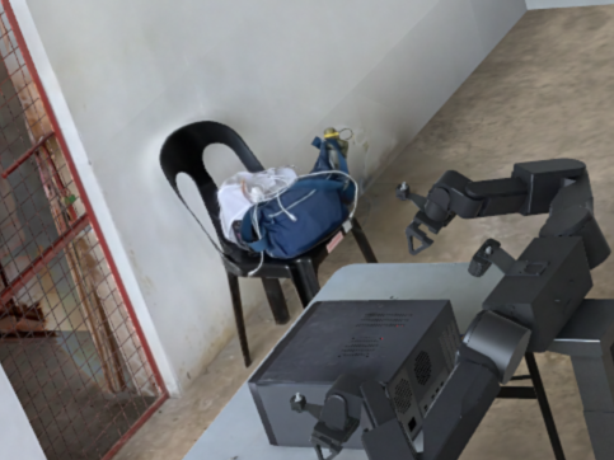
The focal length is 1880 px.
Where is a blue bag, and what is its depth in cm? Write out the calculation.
Location: (315, 216)
Edges: (283, 192), (314, 246)
Size in pixels = sqrt((314 - 283)**2 + (246 - 192)**2) = 62 px
True size ~ 19.1 cm
Distance from the camera = focal length * true size / size in pixels = 1880 * 19.1 / 62 = 579.2 cm
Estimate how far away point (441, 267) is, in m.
4.731
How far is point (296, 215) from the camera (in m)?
5.674
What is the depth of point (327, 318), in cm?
431.4
